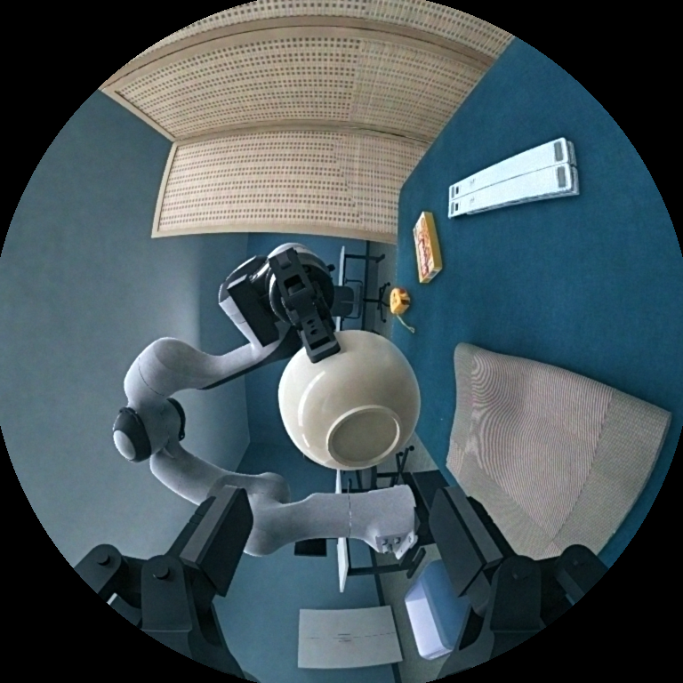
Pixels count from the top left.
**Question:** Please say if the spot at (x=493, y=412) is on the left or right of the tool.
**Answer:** The spot at (x=493, y=412)? right.

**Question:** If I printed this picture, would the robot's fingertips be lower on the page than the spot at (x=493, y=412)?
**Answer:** Yes.

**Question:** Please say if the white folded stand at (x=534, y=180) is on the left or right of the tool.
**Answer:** The white folded stand at (x=534, y=180)? right.

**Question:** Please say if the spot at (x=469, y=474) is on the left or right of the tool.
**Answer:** The spot at (x=469, y=474)? right.

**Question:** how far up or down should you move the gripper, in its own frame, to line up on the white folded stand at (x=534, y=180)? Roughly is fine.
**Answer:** Move 22 cm up.

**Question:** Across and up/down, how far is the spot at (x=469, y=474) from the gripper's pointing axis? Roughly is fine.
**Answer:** Shift 19 cm right and 16 cm down.

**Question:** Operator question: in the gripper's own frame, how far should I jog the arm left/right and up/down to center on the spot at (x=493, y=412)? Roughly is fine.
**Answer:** The gripper should go 19 cm right and 5 cm down.

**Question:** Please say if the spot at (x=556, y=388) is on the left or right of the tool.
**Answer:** The spot at (x=556, y=388)? right.

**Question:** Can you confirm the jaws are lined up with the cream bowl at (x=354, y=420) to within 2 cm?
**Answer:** Yes.

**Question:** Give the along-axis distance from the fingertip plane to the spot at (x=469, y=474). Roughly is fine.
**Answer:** The spot at (x=469, y=474): 20 cm.

